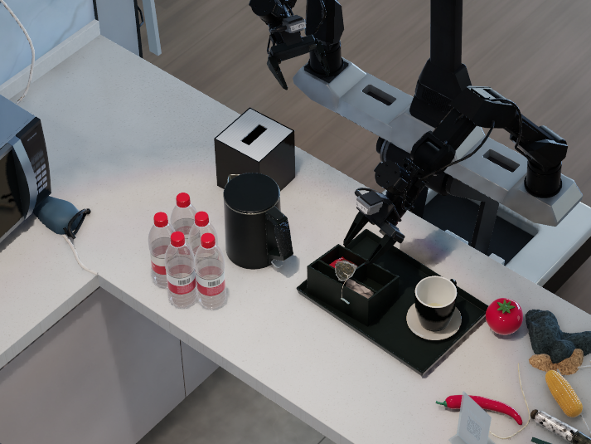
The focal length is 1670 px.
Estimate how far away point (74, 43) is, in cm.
418.8
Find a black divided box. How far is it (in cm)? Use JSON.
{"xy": [359, 308], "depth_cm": 355.3}
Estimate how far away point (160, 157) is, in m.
3.944
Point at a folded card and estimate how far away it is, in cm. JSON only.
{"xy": [476, 440], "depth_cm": 331.9}
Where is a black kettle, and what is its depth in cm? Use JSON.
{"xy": [250, 247], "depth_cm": 364.5}
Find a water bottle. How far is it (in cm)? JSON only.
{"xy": [208, 265], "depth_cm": 350.9}
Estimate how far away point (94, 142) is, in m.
3.978
